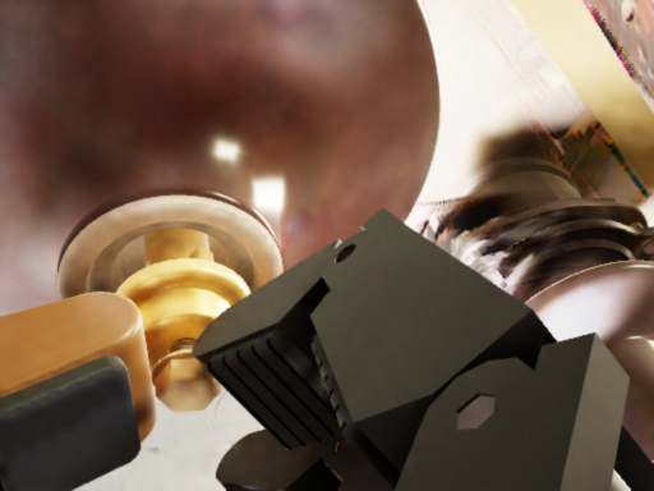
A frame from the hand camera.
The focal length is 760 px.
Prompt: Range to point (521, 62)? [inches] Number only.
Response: 18.0

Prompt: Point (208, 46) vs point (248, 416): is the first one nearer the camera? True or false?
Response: True.

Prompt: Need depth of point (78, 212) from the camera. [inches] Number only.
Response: 5.3

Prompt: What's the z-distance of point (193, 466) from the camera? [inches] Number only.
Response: 45.0

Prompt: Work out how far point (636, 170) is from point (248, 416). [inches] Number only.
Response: 32.6

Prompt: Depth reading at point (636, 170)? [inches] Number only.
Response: 20.9

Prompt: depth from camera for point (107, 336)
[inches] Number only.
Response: 4.7

